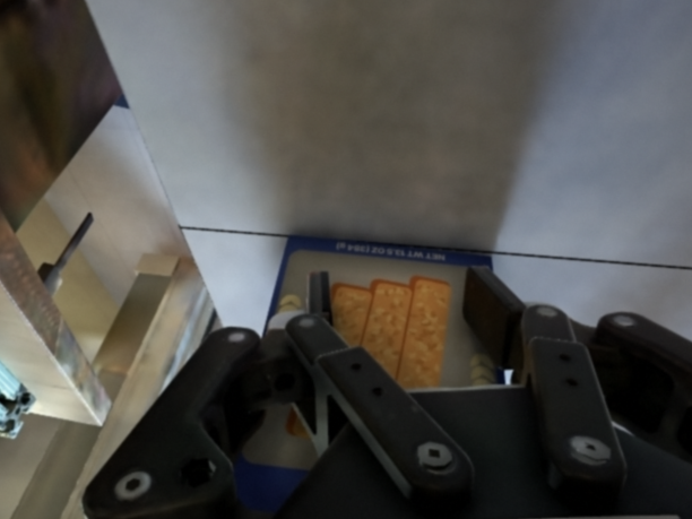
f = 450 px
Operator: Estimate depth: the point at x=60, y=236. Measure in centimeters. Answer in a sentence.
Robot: The camera sees the point at x=60, y=236 at a depth of 142.0 cm.
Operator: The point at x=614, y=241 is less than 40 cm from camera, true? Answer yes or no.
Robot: yes
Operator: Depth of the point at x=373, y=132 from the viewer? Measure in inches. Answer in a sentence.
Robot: The point at x=373, y=132 is at a depth of 6.2 in.
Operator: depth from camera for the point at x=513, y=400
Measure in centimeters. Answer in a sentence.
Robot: The point at x=513, y=400 sits 9.4 cm from the camera.
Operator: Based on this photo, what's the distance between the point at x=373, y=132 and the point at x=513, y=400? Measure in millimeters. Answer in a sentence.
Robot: A string stretched from the point at x=373, y=132 to the point at x=513, y=400 would measure 100 mm.
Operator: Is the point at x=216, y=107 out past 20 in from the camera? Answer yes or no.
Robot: no
